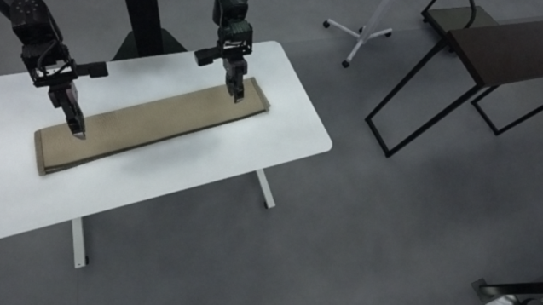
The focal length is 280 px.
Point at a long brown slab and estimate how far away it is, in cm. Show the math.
Pixel: (126, 135)
Edge pixels: (35, 153), (264, 93)
Apparent size = √((264 − 35)² + (153 − 93)²) = 237 px
True size ≈ 80.4 cm
Depth = focal length × true size ÷ apparent size = 280 × 80.4 ÷ 237 = 95.0 cm
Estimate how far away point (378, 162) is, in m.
2.02
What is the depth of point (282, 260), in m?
1.59
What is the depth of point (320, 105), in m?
2.21
